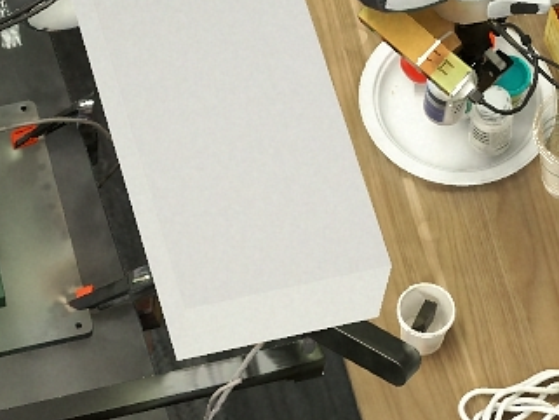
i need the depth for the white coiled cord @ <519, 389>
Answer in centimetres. 373 cm
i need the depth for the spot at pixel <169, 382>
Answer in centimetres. 338 cm
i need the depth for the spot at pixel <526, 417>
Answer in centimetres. 374 cm
